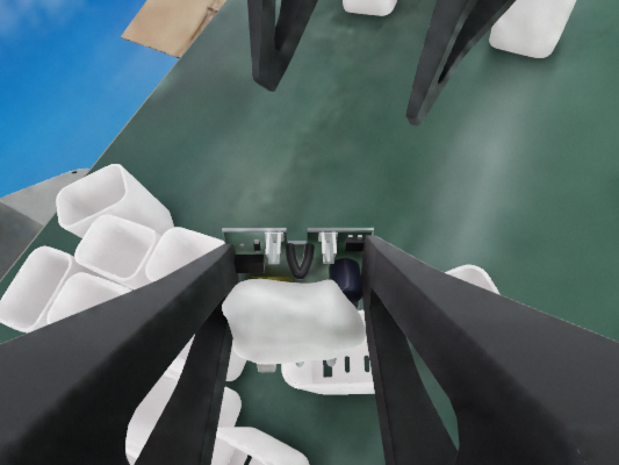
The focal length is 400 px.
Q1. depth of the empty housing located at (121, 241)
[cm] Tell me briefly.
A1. Estimated at 23.2 centimetres.

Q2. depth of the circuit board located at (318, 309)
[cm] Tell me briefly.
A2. Estimated at 8.9 centimetres.

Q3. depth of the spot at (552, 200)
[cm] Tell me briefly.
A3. Estimated at 22.4 centimetres.

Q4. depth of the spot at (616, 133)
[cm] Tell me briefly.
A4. Estimated at 23.3 centimetres.

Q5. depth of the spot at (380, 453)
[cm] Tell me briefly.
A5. Estimated at 18.9 centimetres.

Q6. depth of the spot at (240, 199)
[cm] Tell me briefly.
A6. Estimated at 26.6 centimetres.

